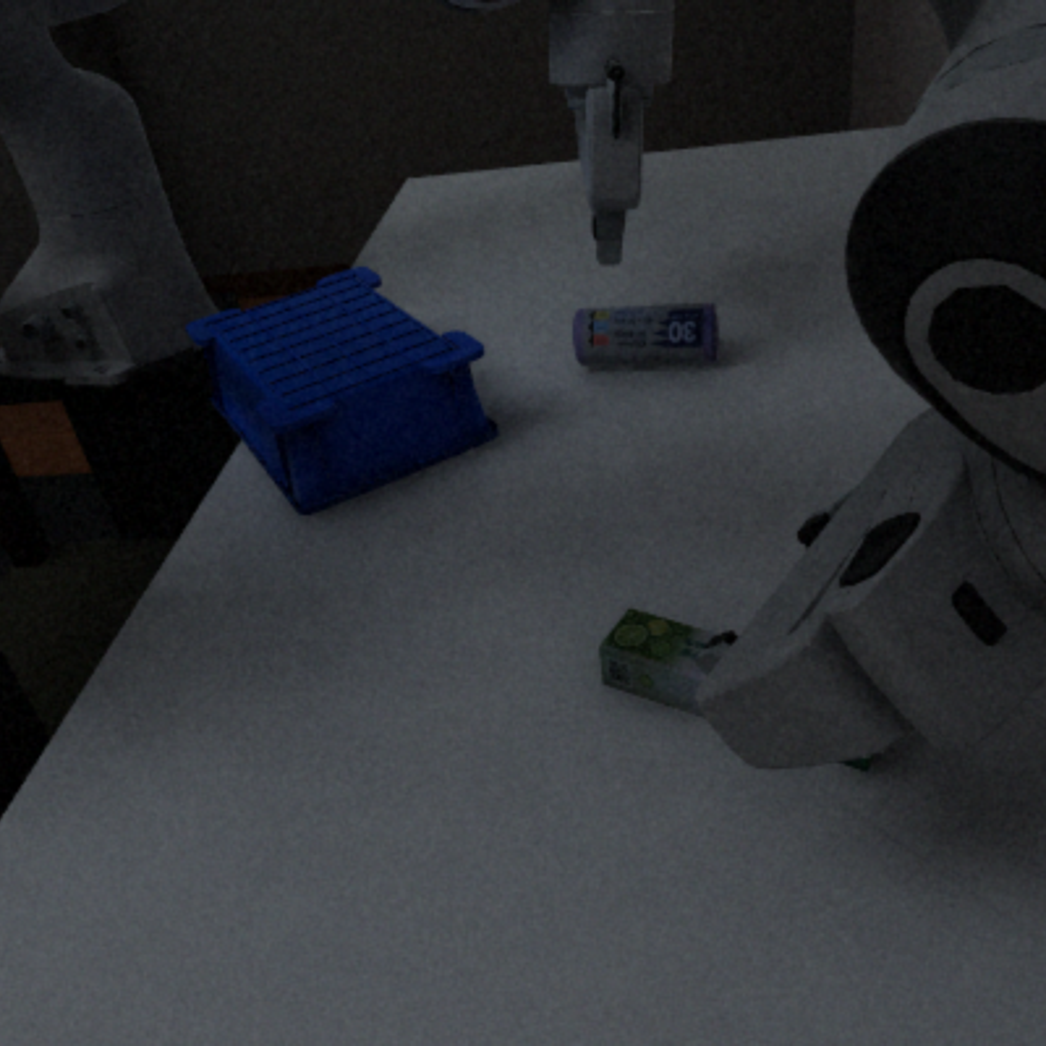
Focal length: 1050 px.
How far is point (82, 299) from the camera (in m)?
0.93
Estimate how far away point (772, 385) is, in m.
0.80
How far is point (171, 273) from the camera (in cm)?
95.3
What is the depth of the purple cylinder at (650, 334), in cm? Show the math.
True span ≈ 11.4 cm
Edges: (573, 337), (718, 332)
Apparent span = √((718 − 573)² + (337 − 332)²) = 145 px
Distance from the camera = focal length × true span ÷ apparent span = 1050 × 11.4 ÷ 145 = 82.6 cm
